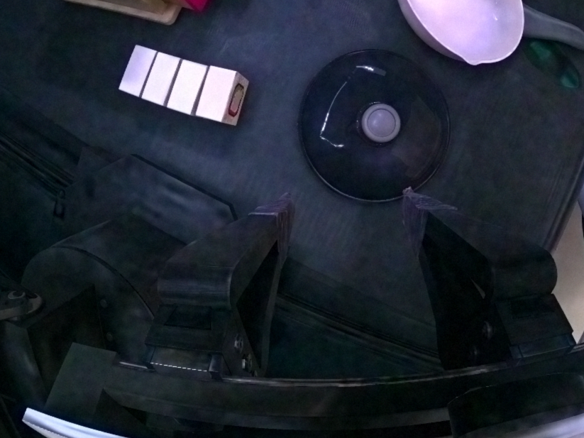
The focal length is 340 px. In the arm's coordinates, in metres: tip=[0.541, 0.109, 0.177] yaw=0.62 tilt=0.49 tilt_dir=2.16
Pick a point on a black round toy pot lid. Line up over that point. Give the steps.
Black round toy pot lid: at (366, 107)
Spot straight below the gripper: (339, 177)
Offset right in the image: about 0.020 m
Offset up in the image: about 0.051 m
Image right, in the arm's axes = (cos(yaw), sin(yaw)) = (cos(0.62), sin(0.62)) = (0.814, 0.581)
Image up, in the arm's axes = (-sin(yaw), cos(yaw)) = (-0.581, 0.814)
Move = offset right * image right + offset up * image up = 0.020 * (0.814, 0.581) + 0.051 * (-0.581, 0.814) = (-0.013, 0.053) m
Target = tip + move = (0.541, 0.109) + (-0.013, 0.053) = (0.528, 0.162) m
Length of the move = sqrt((-0.013)^2 + 0.053^2) = 0.055 m
Already lined up (within 0.02 m)? 0.055 >= 0.02, so no
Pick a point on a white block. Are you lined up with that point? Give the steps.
White block: at (140, 64)
Spot straight below the gripper: (339, 177)
Offset right in the image: about -0.144 m
Offset up in the image: about 0.089 m
Image right, in the arm's axes = (cos(yaw), sin(yaw)) = (cos(0.62), sin(0.62)) = (0.814, 0.581)
Image up, in the arm's axes = (-sin(yaw), cos(yaw)) = (-0.581, 0.814)
Move = offset right * image right + offset up * image up = -0.144 * (0.814, 0.581) + 0.089 * (-0.581, 0.814) = (-0.169, -0.011) m
Target = tip + move = (0.541, 0.109) + (-0.169, -0.011) = (0.372, 0.098) m
Length of the move = sqrt((-0.169)^2 + (-0.011)^2) = 0.169 m
Lined up (within 0.02 m)? 0.169 >= 0.02, so no
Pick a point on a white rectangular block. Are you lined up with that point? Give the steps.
White rectangular block: at (191, 83)
Spot straight below the gripper: (339, 177)
Offset right in the image: about -0.101 m
Offset up in the image: about 0.070 m
Image right, in the arm's axes = (cos(yaw), sin(yaw)) = (cos(0.62), sin(0.62)) = (0.814, 0.581)
Image up, in the arm's axes = (-sin(yaw), cos(yaw)) = (-0.581, 0.814)
Move = offset right * image right + offset up * image up = -0.101 * (0.814, 0.581) + 0.070 * (-0.581, 0.814) = (-0.123, -0.002) m
Target = tip + move = (0.541, 0.109) + (-0.123, -0.002) = (0.418, 0.107) m
Length of the move = sqrt((-0.123)^2 + (-0.002)^2) = 0.123 m
Lined up (within 0.02 m)? 0.123 >= 0.02, so no
